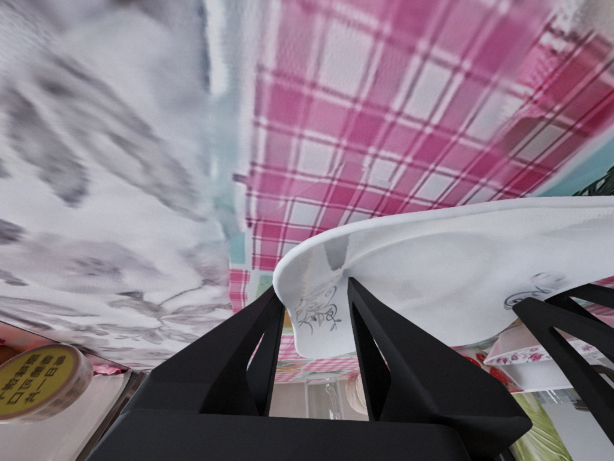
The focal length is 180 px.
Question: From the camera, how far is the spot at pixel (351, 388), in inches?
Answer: Approximately 17.1 inches

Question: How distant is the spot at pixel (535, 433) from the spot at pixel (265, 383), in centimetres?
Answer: Approximately 80.6 centimetres

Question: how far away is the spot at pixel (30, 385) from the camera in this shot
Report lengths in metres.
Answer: Approximately 0.152 metres

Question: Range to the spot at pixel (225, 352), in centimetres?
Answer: Approximately 5.0 centimetres

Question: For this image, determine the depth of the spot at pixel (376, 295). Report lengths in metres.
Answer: Approximately 0.135 metres

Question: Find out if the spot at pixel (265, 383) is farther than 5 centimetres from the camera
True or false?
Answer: True

